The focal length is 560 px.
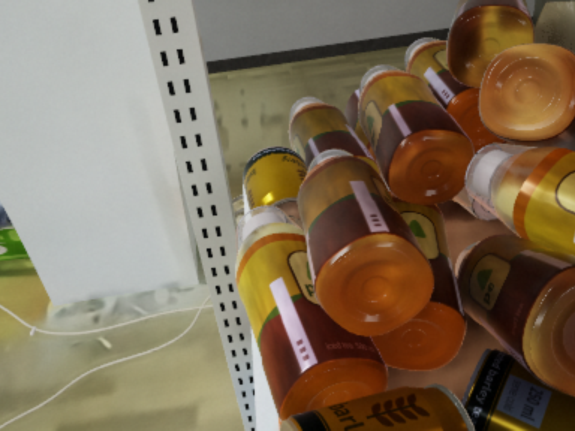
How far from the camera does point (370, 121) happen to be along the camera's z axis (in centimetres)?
49.4

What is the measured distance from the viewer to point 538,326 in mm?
272

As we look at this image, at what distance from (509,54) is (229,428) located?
4.249 feet

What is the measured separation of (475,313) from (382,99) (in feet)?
0.683

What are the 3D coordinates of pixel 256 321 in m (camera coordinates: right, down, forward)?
(-0.021, 0.072, 0.378)

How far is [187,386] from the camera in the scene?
1.577 m

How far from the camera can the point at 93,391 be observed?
160.2 cm

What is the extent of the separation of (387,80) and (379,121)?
0.057m

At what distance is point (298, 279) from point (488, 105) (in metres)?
0.181

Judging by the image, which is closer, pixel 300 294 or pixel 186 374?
pixel 300 294

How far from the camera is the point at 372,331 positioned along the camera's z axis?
0.332m

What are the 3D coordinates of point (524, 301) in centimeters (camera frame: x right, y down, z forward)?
(12.2, 4.4, 28.4)

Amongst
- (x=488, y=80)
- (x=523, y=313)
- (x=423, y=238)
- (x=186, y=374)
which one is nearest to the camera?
(x=523, y=313)

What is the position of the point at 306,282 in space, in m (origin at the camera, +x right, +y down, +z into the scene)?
(0.013, 0.045, 0.371)

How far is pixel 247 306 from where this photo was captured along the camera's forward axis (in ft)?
1.304

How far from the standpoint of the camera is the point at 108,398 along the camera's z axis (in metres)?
1.574

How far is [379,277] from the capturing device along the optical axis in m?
0.322

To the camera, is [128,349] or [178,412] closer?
[178,412]

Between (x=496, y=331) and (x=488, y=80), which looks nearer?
(x=496, y=331)

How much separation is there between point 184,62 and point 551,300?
1.499 ft

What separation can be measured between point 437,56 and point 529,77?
7.63 inches

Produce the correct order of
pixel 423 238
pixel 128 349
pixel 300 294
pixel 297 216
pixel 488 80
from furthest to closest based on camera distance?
1. pixel 128 349
2. pixel 297 216
3. pixel 423 238
4. pixel 488 80
5. pixel 300 294

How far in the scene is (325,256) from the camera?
31.9 centimetres
